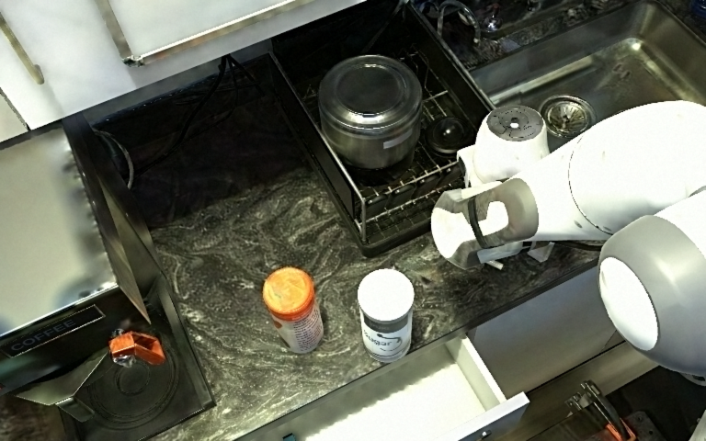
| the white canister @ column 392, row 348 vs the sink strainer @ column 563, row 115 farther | sink strainer |
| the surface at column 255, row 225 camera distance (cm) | 122 |
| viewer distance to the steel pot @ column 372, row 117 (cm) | 104 |
